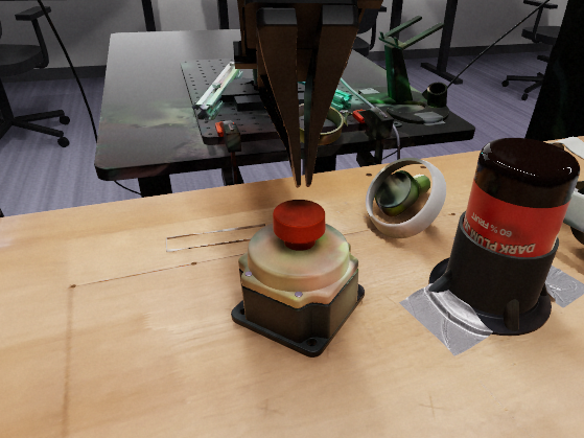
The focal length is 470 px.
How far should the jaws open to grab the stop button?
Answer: 0.101 m.
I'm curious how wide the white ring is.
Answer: 0.085 m.
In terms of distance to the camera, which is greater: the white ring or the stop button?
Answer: The white ring.
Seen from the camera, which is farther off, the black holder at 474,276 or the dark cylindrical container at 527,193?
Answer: The black holder.
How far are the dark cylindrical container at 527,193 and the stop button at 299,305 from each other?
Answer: 0.178 m.
